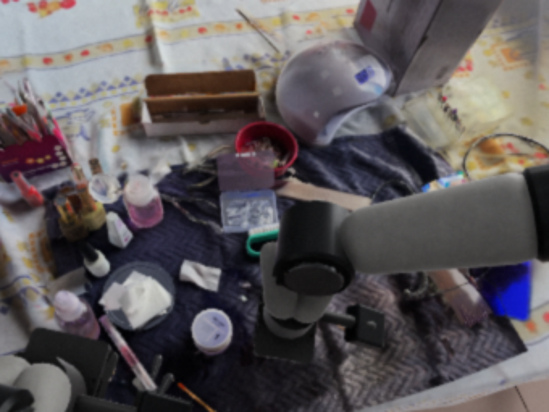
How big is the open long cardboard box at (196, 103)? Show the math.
True size ≈ 20.5 cm
Edge pixels: (142, 106), (263, 100)
Apparent size = sqrt((263 - 142)^2 + (106 - 100)^2) = 121 px
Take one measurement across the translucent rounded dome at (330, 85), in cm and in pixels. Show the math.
True size ≈ 14.5 cm
Edge pixels: (303, 47), (353, 117)
Apparent size = sqrt((353 - 303)^2 + (117 - 47)^2) = 86 px
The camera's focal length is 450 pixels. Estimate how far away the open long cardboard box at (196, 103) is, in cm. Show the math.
Distance from the camera = focal length * true size / apparent size = 450 * 20.5 / 121 = 76.2 cm
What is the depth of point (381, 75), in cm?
70.6
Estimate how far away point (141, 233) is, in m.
0.668
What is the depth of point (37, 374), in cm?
28.5
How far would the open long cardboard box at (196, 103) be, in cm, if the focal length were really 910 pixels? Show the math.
Distance from the camera = focal length * true size / apparent size = 910 * 20.5 / 121 = 154.2 cm
